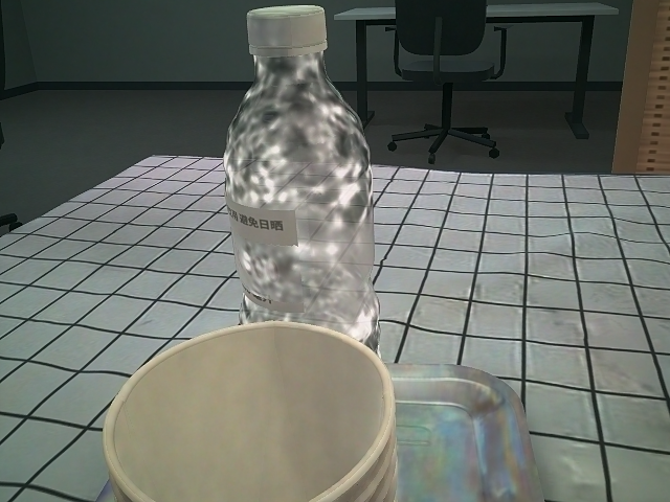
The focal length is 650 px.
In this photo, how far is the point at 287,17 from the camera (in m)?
0.211

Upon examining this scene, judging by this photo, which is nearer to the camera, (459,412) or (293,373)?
(293,373)

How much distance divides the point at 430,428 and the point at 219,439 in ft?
0.559

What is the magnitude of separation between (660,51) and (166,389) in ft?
3.395

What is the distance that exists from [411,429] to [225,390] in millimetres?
169

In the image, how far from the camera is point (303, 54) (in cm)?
21.7

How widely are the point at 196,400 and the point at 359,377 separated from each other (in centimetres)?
4.7

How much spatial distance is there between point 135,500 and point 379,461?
51 mm

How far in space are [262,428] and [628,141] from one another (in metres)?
1.005

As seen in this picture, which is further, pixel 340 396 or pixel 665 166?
pixel 665 166

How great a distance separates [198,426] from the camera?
0.184 m

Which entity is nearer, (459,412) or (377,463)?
(377,463)

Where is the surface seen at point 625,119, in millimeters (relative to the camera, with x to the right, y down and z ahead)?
(462, -209, 1029)

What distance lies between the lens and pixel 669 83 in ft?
3.277

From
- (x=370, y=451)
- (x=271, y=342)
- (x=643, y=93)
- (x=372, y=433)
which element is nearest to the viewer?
(x=370, y=451)

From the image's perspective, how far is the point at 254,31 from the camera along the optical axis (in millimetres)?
217

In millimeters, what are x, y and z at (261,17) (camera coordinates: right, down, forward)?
(-24, -77, 213)

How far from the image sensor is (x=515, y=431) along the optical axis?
314mm

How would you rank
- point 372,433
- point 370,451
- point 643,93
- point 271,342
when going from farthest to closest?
point 643,93
point 271,342
point 372,433
point 370,451

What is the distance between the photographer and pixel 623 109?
1.024 m

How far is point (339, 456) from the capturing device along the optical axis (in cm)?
18.9

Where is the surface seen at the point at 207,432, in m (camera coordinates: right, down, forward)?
(-0.037, 0.052, 0.187)

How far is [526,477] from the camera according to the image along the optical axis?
288 mm
